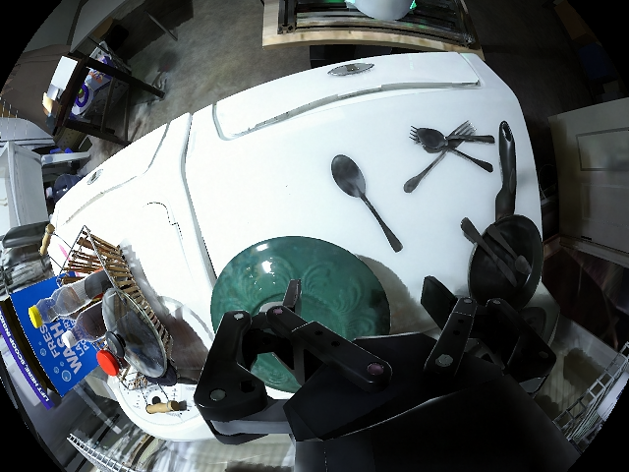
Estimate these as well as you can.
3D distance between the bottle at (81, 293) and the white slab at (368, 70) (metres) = 0.685
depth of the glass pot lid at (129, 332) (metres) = 0.290
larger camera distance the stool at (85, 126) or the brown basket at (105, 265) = stool
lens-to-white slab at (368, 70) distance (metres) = 0.368
